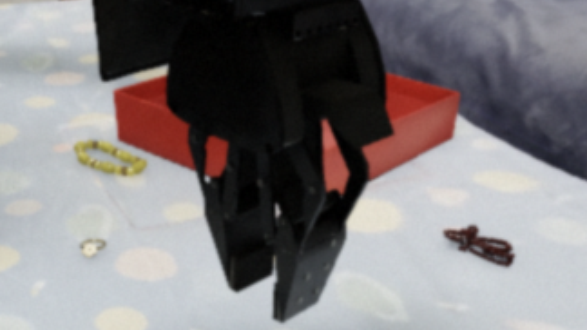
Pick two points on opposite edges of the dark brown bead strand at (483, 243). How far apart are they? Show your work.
Real size ≈ 5.7 cm
Edges: (446, 230), (514, 255)
Size in the image = sqrt((514 - 446)^2 + (255 - 230)^2) = 72 px
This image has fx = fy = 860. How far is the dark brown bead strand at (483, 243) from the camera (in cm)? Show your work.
Depth = focal length * real size / size in the image = 860 * 5.7 / 72 = 68.1 cm
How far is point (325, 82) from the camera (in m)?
0.368
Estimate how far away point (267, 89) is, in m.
0.337
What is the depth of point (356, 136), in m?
0.345
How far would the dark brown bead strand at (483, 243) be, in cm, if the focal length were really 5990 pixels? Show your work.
Depth = focal length * real size / size in the image = 5990 * 5.7 / 72 = 474.2 cm
